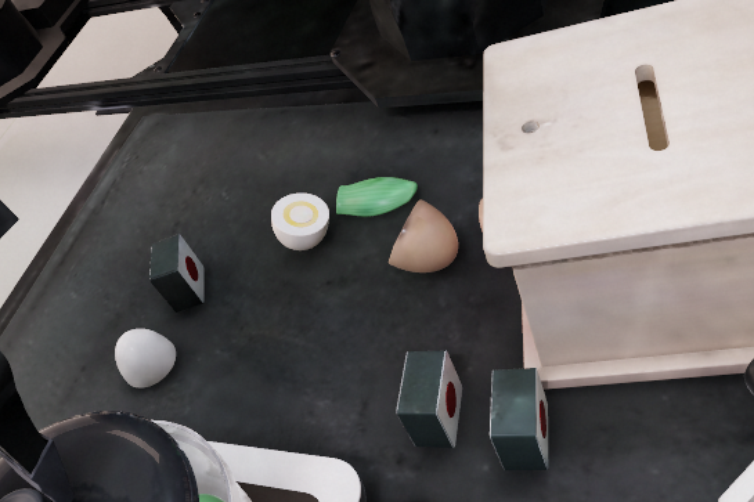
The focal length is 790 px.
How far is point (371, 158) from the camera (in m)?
0.57
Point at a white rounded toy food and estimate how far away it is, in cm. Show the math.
Position in the image: (307, 215)
Edges: (271, 221), (329, 221)
Size in the image = 329 - 271 = 58 px
True size ~ 3.8 cm
Depth = focal length * true size / size in the image = 790 * 3.8 / 58 = 51.8 cm
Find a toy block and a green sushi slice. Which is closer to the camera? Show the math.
Toy block: at (180, 281), depth ~ 51.8 cm
Green sushi slice: at (418, 410), depth ~ 38.1 cm
Compare the depths: 38.1 < 51.8
Closer: green sushi slice
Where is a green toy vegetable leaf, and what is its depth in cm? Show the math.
Position in the image: (396, 195)
Edges: (336, 203), (416, 189)
Size in the image = sqrt((416 - 336)**2 + (203 - 189)**2) = 81 px
True size ~ 5.6 cm
Depth = focal length * true size / size in the image = 790 * 5.6 / 81 = 54.6 cm
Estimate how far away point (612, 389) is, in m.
0.39
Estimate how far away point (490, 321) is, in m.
0.44
